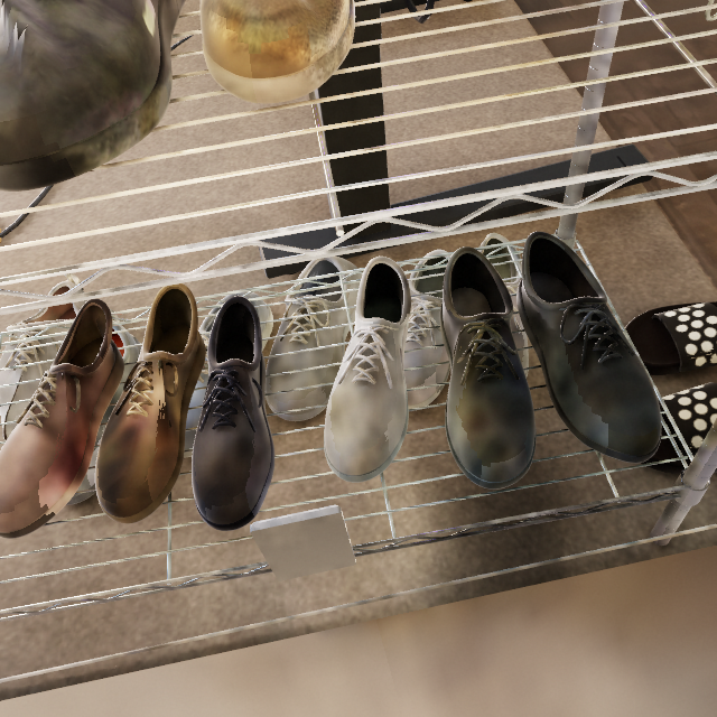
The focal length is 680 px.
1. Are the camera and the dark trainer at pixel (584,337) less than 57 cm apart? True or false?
False
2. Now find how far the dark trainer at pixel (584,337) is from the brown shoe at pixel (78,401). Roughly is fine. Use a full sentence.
The vector from the brown shoe at pixel (78,401) to the dark trainer at pixel (584,337) has a length of 56 cm.
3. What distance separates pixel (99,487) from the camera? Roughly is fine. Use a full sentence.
Seen from the camera, pixel (99,487) lies at a depth of 72 cm.
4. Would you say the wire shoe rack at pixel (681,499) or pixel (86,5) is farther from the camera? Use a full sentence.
Of the wire shoe rack at pixel (681,499) and pixel (86,5), the camera is farther from the wire shoe rack at pixel (681,499).
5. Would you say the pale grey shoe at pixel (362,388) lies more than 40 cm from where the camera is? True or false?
True
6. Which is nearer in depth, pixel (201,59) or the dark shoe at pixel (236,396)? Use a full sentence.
The nearer to the camera, of pixel (201,59) and the dark shoe at pixel (236,396), is the dark shoe at pixel (236,396).
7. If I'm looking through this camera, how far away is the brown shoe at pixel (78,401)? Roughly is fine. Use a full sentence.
The brown shoe at pixel (78,401) is at a depth of 75 cm.
